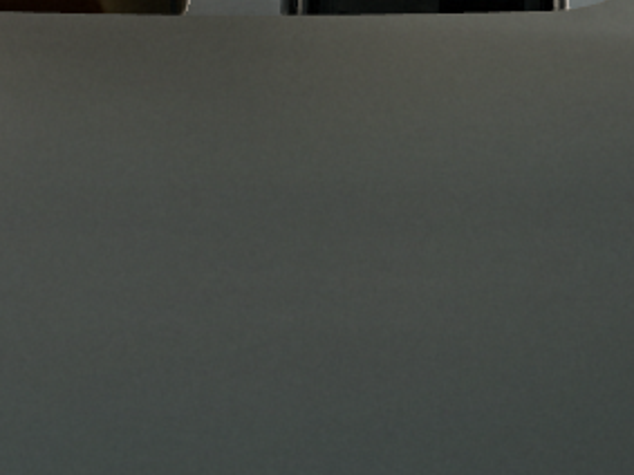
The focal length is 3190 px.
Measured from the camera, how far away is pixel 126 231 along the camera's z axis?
33.3 centimetres

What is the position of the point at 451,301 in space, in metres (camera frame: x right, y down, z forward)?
(0.014, 0.007, 0.334)

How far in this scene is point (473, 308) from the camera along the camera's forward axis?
0.34 metres

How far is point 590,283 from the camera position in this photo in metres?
0.33

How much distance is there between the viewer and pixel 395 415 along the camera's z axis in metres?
0.34

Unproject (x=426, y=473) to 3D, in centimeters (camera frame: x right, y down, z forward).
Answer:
(1.2, 2.6, 34.9)

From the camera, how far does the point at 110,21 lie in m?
0.34

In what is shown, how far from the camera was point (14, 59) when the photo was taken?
1.110ft

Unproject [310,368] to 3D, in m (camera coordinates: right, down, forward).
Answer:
(-0.001, 0.014, 0.340)

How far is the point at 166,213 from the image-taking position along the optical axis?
0.33 metres

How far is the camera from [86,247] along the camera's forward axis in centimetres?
33.4

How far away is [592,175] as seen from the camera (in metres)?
0.33
